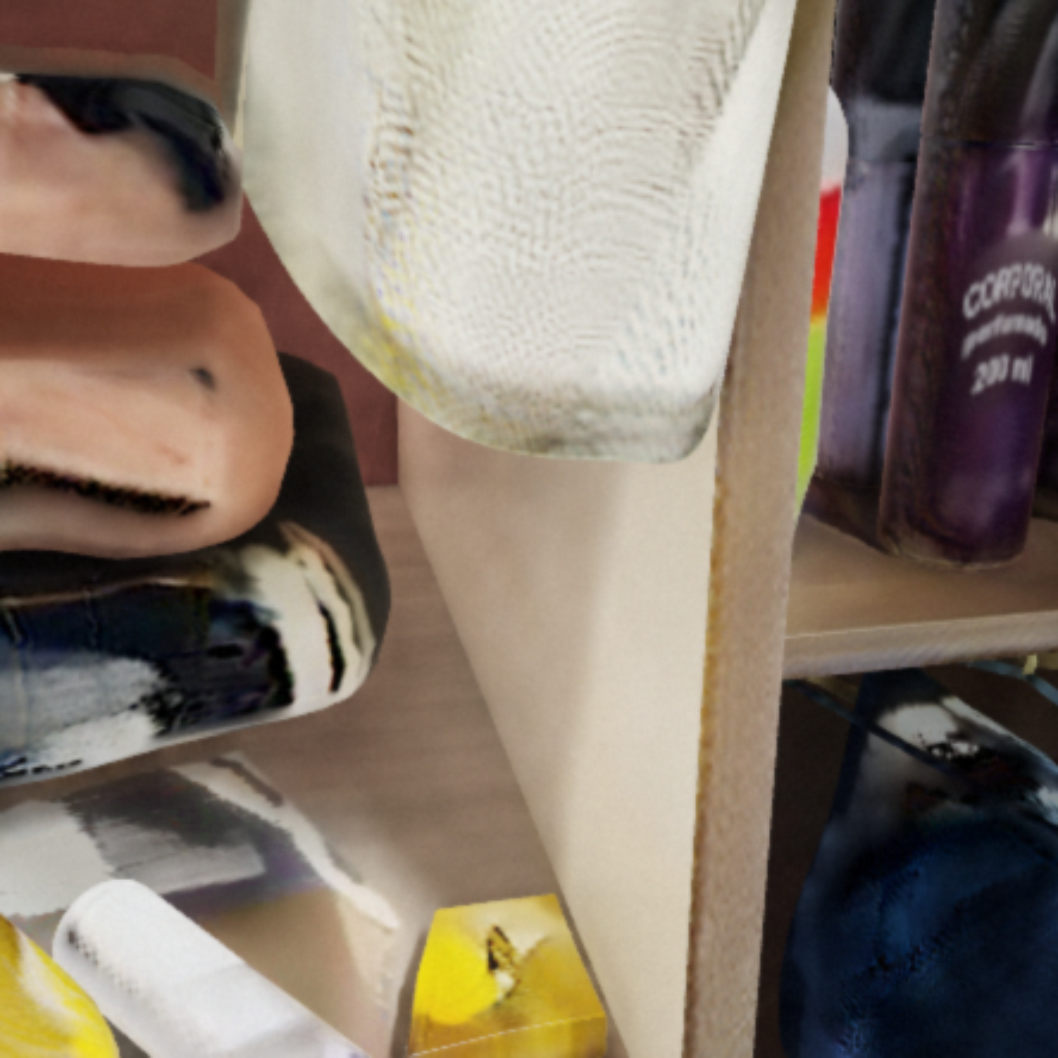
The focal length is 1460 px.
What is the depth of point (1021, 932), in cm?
61.2
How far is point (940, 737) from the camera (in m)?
0.663
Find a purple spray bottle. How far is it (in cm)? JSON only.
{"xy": [951, 463], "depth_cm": 46.6}
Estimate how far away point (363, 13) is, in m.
0.182
